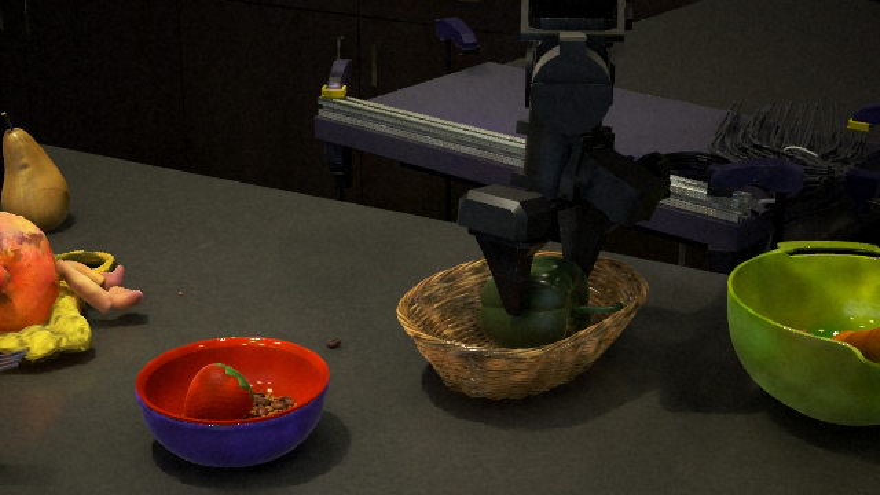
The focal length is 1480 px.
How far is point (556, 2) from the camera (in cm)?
109.4
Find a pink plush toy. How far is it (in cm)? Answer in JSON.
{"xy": [24, 270], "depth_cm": 119.8}
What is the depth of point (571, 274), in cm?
116.0
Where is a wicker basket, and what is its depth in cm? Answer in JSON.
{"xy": [494, 382], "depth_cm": 109.5}
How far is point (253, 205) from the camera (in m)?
1.535
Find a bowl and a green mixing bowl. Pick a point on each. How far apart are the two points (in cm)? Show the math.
Bowl: at (226, 446), depth ≈ 100.0 cm
Green mixing bowl: at (851, 398), depth ≈ 103.0 cm
Offset across the image ≈ 43.1 cm
Depth offset = 103.0 - 100.0 = 3.0 cm
Distance = √(offset across the image² + depth offset²) = √(43.1² + 3.0²) = 43.2 cm
